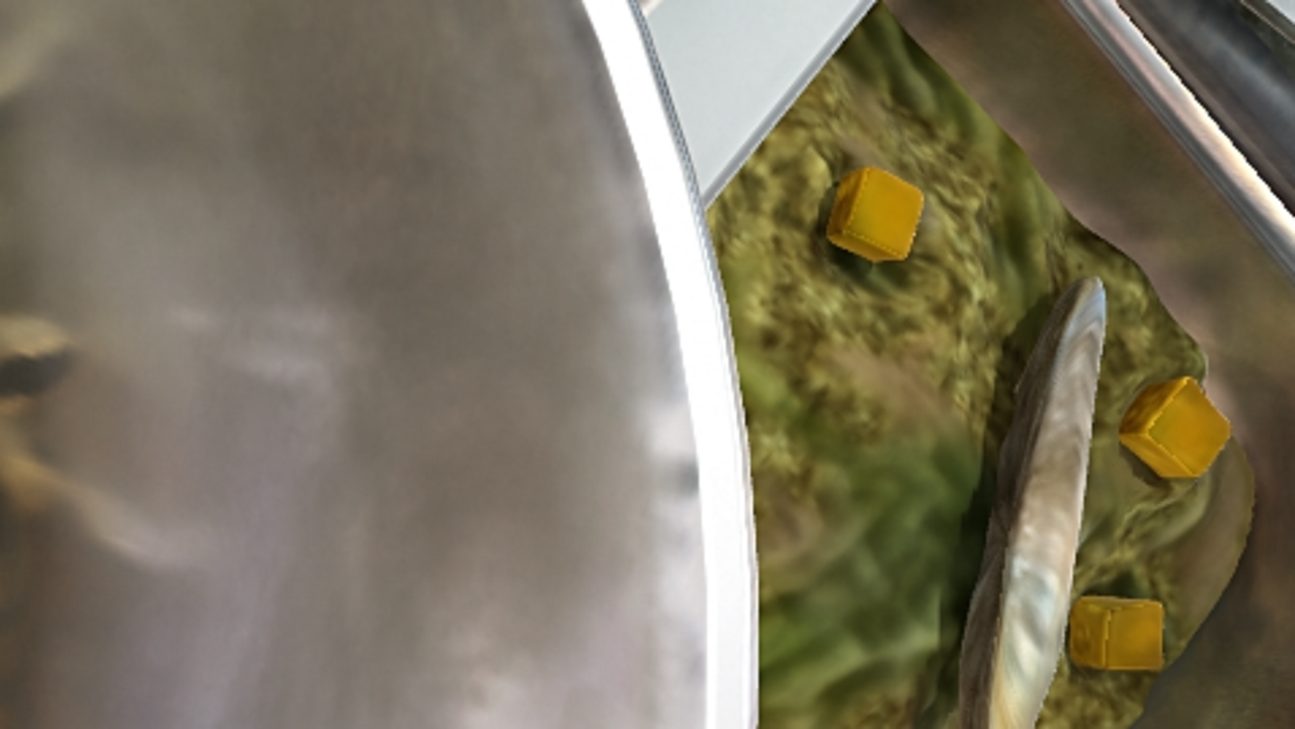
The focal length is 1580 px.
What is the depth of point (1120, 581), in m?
0.451
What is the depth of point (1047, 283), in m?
0.405
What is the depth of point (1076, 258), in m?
0.419
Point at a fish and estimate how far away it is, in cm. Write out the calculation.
Position in the image: (1025, 565)
Opposite edges: (986, 539), (1075, 557)
Size in pixels = √((1075 - 986)² + (557 - 539)²) = 91 px
Physical size ≈ 2.0 cm
Depth = focal length × physical size / size in pixels = 1580 × 2.0 / 91 = 34.7 cm
